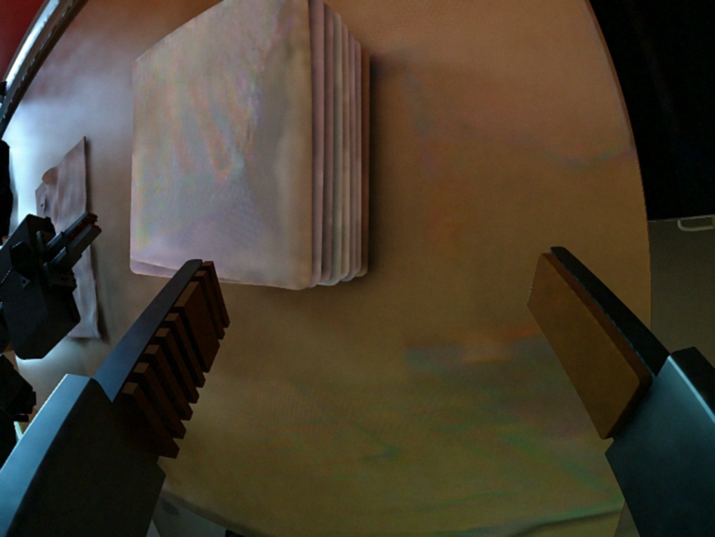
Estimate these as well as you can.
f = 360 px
From where the picture was taken, the spot at pixel column 571, row 156 is about 186 millimetres away.
The spot at pixel column 292, row 259 sits 167 millimetres from the camera.
The camera is separated from the spot at pixel column 613, row 517 by 184 millimetres.
From the viewpoint of this photo, the spot at pixel column 24, row 331 is 254 millimetres away.
